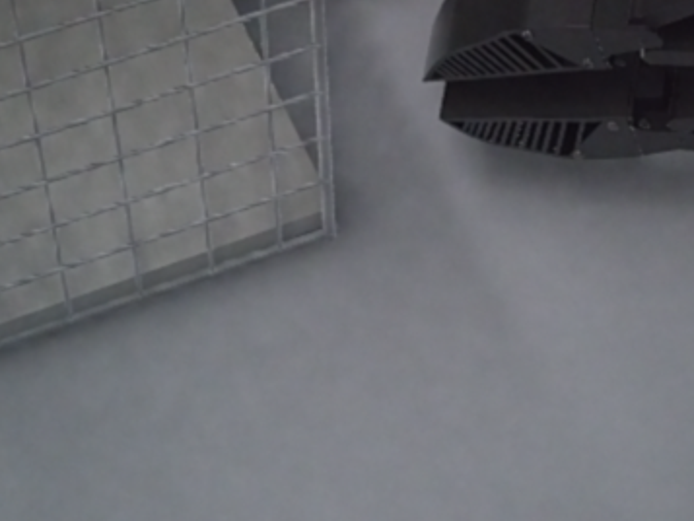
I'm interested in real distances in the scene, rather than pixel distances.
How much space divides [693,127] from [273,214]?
0.140 metres

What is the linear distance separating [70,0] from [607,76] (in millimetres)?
190

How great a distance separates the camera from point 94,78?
1.157 metres

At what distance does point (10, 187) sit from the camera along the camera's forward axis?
1134mm

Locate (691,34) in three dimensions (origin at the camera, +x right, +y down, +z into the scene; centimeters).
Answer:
(10.5, -6.9, 106.4)

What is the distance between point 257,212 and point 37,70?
92 mm

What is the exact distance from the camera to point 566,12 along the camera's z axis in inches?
41.86

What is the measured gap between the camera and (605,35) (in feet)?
3.481

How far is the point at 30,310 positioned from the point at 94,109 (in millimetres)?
79

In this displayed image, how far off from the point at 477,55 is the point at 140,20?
0.464 feet

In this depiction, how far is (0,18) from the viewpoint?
3.838 feet

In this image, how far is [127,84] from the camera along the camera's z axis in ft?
3.791

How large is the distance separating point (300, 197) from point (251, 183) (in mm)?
17

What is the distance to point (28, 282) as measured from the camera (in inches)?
42.89

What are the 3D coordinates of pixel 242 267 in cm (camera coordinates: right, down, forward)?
(-3.4, 0.2, 113.1)

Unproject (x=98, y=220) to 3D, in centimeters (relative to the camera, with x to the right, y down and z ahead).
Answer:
(-8.0, -1.3, 112.7)

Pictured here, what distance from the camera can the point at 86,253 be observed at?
1.121m

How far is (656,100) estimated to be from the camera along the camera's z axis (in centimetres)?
109.8
